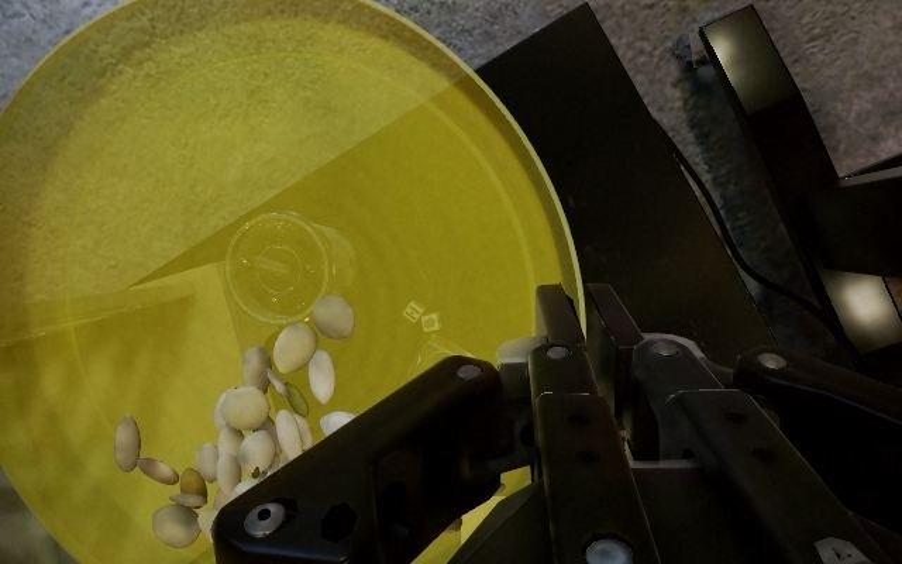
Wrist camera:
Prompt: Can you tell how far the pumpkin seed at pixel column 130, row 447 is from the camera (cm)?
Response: 20.1 cm

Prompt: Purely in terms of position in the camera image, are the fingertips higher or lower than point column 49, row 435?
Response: higher

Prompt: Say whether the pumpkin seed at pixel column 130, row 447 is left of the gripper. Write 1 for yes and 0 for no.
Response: 1

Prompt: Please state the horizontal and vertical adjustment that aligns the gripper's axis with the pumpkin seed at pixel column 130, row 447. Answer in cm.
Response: left 13.5 cm, then down 5.1 cm

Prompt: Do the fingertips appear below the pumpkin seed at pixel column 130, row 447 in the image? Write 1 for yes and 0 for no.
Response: 0

